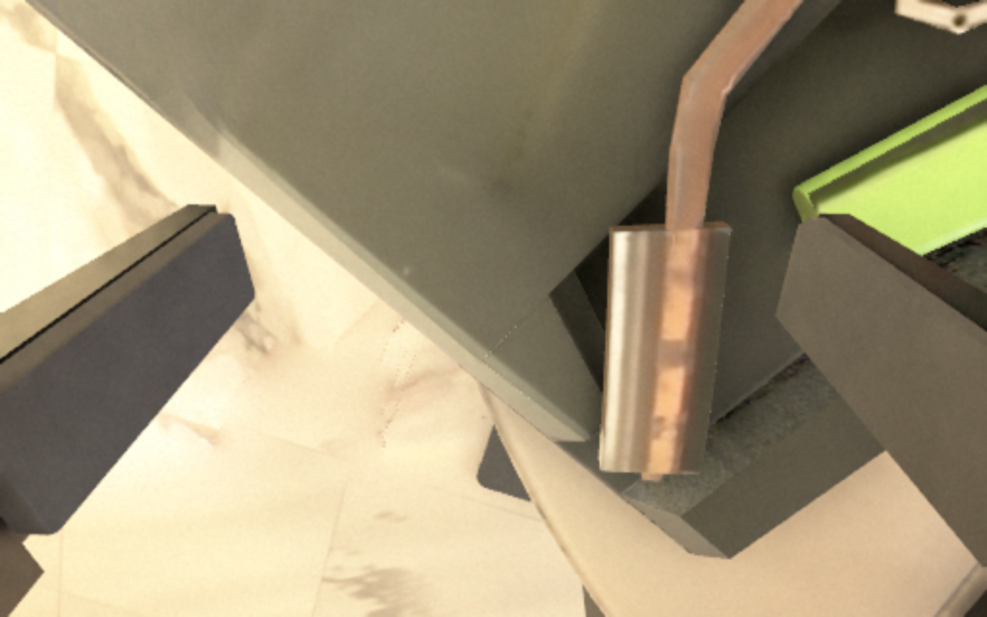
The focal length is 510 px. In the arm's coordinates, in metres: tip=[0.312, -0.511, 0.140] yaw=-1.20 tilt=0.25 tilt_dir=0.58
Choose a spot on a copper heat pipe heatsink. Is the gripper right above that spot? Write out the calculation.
Copper heat pipe heatsink: at (662, 402)
Going straight down, the gripper lands at: (522, 214)
Gap right in the picture ≈ 0.038 m
Gap up in the picture ≈ -0.047 m
Picture right, in the arm's axes = (cos(yaw), sin(yaw)) = (cos(-1.20), sin(-1.20)) = (0.362, -0.932)
Picture up, in the arm's axes = (-sin(yaw), cos(yaw)) = (0.932, 0.362)
Move = gap right × picture right + gap up × picture up = 0.038 × (0.362, -0.932) + (-0.047) × (0.932, 0.362) = (-0.030, -0.052) m
Target = tip + move = (0.312, -0.511) + (-0.030, -0.052) = (0.282, -0.563) m
Length of the move = √((-0.030)² + (-0.052)²) = 0.060 m
Lined up (within 0.02 m)? 0.060 ≥ 0.02, so no
